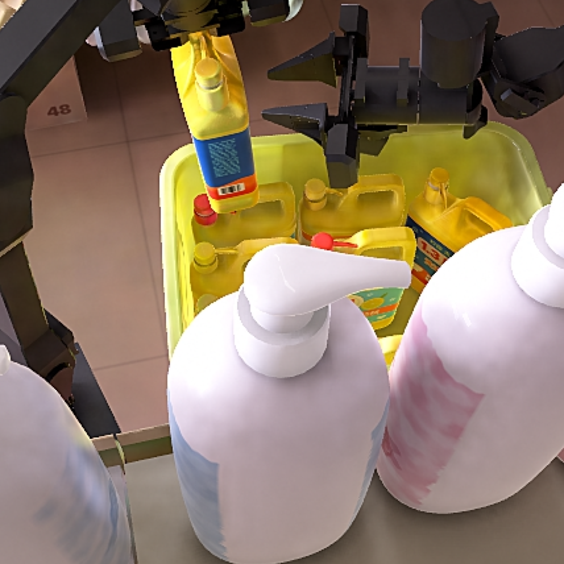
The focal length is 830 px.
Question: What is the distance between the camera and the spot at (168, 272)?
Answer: 1007 mm

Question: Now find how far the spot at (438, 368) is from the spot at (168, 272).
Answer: 699 mm

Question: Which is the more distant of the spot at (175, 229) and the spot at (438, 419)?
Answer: the spot at (175, 229)

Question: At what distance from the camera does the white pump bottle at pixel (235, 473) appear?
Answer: 315 mm

